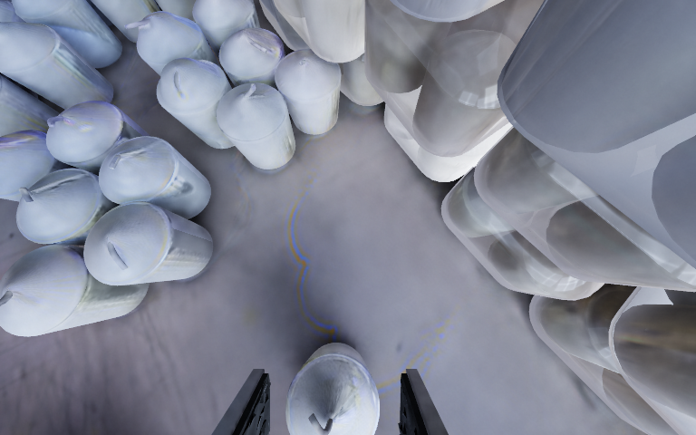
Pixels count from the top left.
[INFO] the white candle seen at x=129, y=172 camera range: 108 mm
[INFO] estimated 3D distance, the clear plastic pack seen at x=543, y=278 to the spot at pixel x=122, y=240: 185 mm
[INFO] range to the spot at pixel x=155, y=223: 105 mm
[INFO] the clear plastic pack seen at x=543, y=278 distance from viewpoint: 105 mm
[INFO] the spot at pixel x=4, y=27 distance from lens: 127 mm
